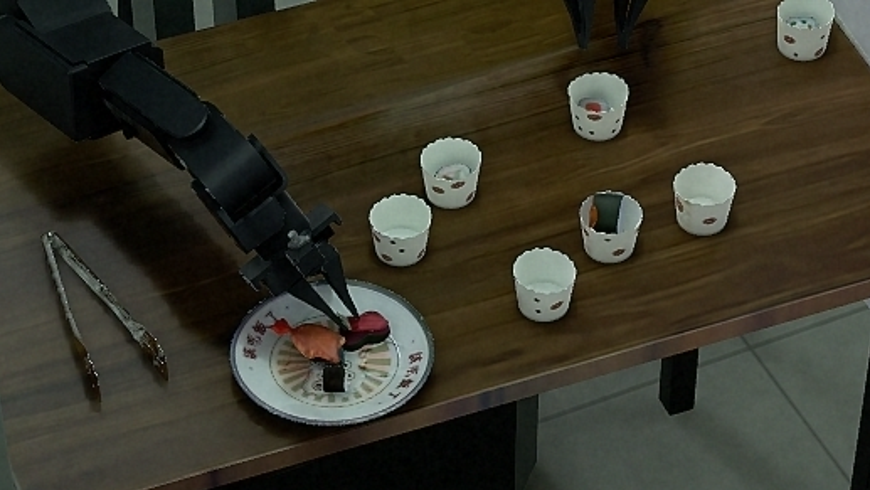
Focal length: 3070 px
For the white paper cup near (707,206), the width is 0.06 m.
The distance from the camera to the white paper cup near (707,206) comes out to 2.98 m.
